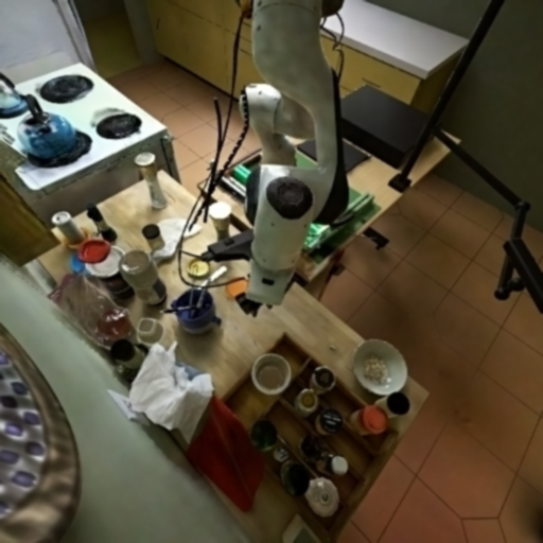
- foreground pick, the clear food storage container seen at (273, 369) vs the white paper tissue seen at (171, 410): The white paper tissue
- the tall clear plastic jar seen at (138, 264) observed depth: 0.742 m
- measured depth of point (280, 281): 0.512 m
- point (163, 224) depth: 1.049 m
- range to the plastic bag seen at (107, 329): 0.762 m
